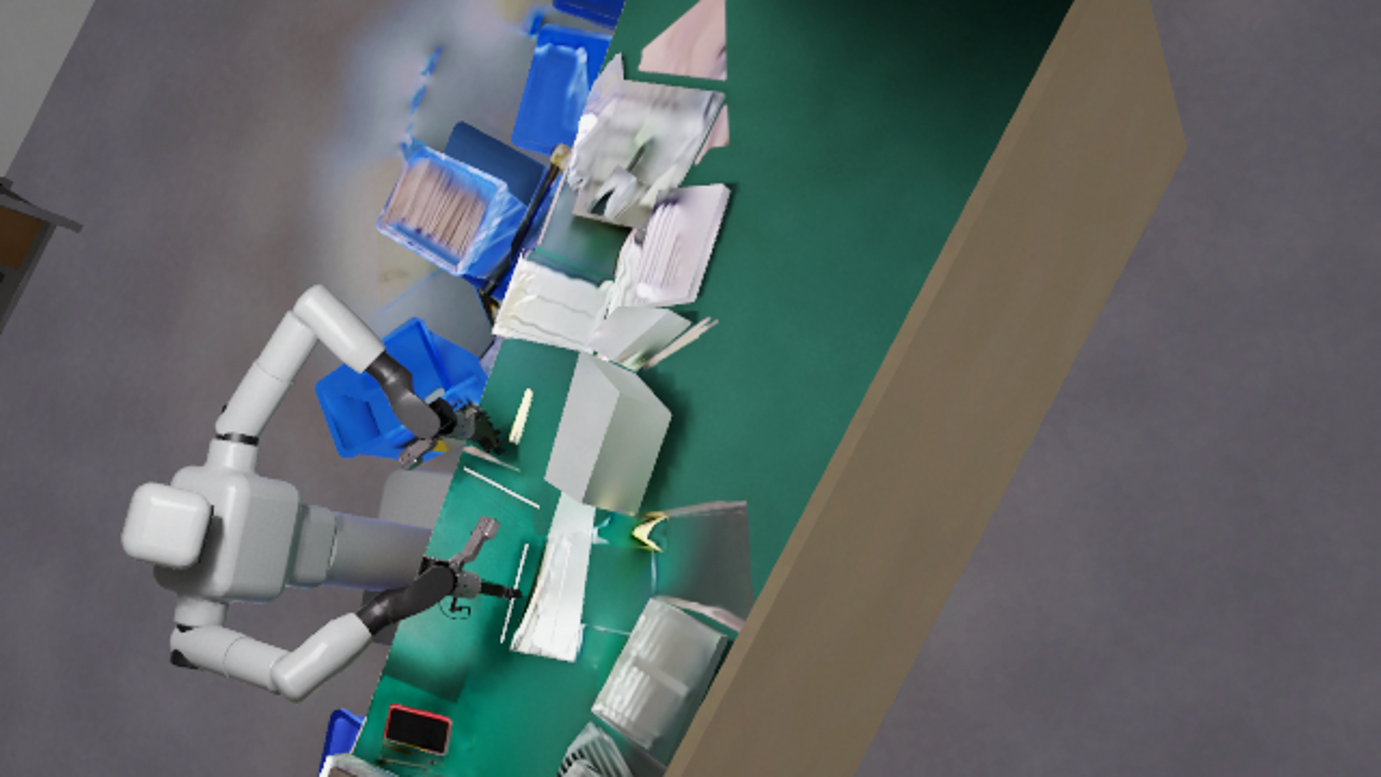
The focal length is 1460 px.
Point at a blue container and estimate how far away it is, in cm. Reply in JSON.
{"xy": [475, 234], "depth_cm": 386.0}
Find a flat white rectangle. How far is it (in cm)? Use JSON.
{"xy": [547, 588], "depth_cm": 319.6}
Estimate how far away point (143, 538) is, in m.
2.741
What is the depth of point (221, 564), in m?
2.907
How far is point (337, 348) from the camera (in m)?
2.952
